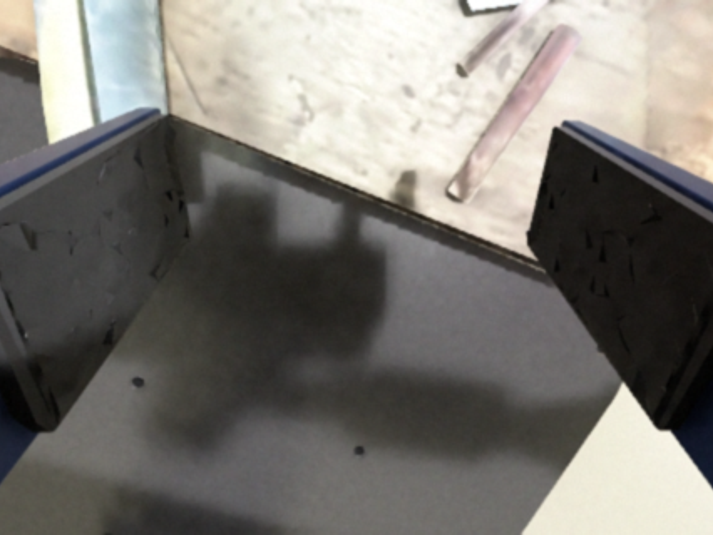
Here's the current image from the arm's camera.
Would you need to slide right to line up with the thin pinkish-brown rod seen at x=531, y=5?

yes

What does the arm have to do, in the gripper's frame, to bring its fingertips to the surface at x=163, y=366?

left by 148 millimetres, down by 198 millimetres, forward by 167 millimetres

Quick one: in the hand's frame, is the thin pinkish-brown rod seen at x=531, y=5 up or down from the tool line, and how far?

up by 31 millimetres

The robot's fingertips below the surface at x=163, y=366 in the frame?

no

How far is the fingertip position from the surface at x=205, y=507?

384 millimetres

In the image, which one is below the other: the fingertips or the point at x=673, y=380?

the point at x=673, y=380

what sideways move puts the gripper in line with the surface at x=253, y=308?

left by 78 millimetres

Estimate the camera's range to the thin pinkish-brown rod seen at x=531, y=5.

155 millimetres

